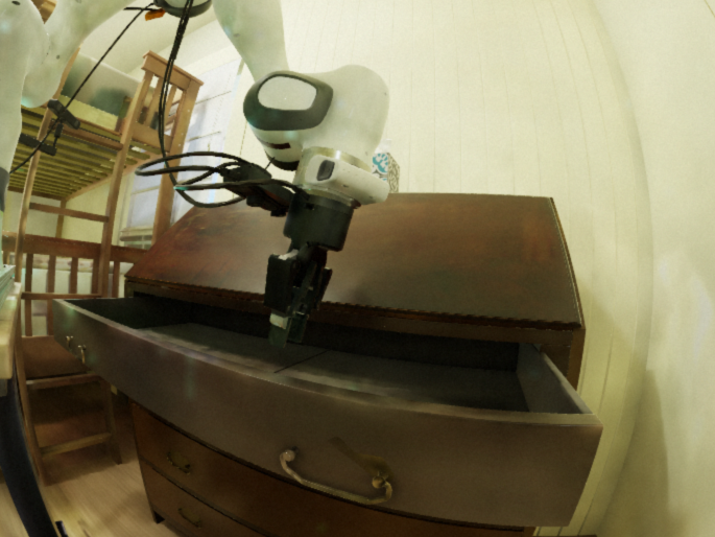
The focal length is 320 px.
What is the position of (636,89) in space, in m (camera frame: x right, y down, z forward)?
(0.915, -0.601, 0.671)

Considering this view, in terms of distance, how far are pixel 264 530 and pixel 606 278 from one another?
3.659ft

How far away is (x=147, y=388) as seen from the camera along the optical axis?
12.49 inches

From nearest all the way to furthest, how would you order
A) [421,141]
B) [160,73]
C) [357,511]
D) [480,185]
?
[357,511] < [480,185] < [421,141] < [160,73]

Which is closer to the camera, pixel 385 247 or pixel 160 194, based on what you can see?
pixel 385 247

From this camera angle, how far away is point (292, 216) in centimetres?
35.4

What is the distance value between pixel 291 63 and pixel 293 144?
3.804 feet

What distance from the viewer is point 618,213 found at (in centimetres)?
75.6

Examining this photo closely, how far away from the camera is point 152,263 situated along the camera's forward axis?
27.82 inches

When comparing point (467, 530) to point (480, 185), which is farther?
point (480, 185)

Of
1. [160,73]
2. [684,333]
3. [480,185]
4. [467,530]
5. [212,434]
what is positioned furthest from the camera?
[160,73]

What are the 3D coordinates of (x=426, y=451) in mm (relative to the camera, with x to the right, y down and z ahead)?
(47, 127, 197)

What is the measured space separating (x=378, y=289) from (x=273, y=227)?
1.067 feet

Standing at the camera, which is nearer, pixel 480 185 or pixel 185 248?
pixel 185 248

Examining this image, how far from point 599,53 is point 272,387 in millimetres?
1411

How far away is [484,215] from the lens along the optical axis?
570 mm

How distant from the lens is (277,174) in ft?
3.920

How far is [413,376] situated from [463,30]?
48.06 inches

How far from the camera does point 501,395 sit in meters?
0.439

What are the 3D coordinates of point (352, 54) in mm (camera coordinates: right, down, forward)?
(-26, -871, 1127)

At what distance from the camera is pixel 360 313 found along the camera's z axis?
1.578 feet

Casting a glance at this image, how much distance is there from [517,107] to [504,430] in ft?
3.439

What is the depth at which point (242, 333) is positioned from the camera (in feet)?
2.656
